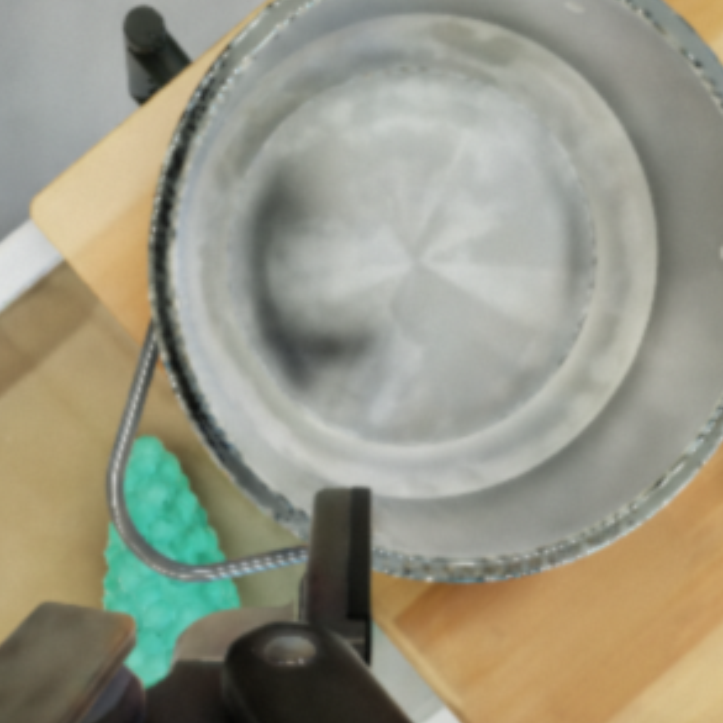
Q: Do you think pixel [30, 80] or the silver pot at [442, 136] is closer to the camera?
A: The silver pot at [442, 136] is in front.
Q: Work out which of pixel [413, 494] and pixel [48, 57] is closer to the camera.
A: Pixel [413, 494] is nearer the lens.
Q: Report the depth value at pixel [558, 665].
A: Maybe 34.8 centimetres.
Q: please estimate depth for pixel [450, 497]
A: It's roughly 32.2 centimetres from the lens.
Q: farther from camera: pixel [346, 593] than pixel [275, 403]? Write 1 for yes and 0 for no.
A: 0
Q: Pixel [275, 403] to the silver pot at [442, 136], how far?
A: About 7.6 centimetres.
